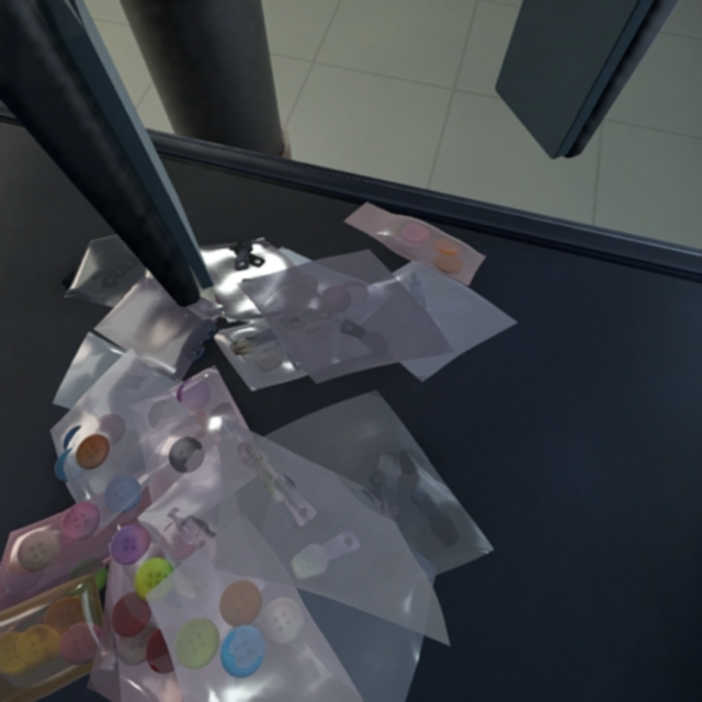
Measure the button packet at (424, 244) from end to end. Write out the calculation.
Actual size ~ 7.5 cm
Endpoints: (356, 210), (476, 270)
Size in the image = sqrt((476 - 356)**2 + (270 - 210)**2) = 134 px
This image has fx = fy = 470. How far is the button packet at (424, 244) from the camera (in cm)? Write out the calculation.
Distance from the camera = focal length * actual size / size in the image = 470 * 7.5 / 134 = 26.3 cm
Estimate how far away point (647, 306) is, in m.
0.250
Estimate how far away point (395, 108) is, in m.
1.884
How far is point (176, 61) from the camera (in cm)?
53.5
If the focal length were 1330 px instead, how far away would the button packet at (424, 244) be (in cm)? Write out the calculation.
Distance from the camera = focal length * actual size / size in the image = 1330 * 7.5 / 134 = 74.4 cm
